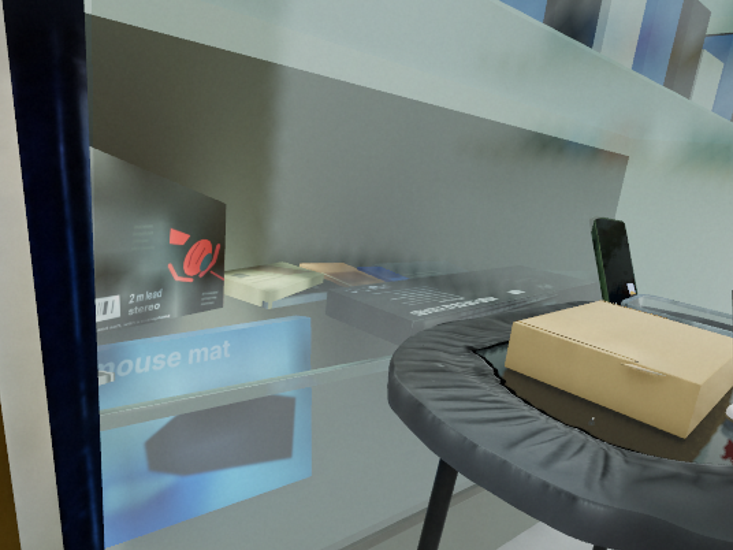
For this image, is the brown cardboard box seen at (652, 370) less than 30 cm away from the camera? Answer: No
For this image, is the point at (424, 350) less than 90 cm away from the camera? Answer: Yes
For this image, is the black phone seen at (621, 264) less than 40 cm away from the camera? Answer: No
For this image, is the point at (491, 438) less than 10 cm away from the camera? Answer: No
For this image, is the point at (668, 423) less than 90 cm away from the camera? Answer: Yes
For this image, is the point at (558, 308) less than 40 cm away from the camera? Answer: No
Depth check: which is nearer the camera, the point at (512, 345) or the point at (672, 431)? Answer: The point at (672, 431)
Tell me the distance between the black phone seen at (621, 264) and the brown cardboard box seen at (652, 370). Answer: 43.3 cm
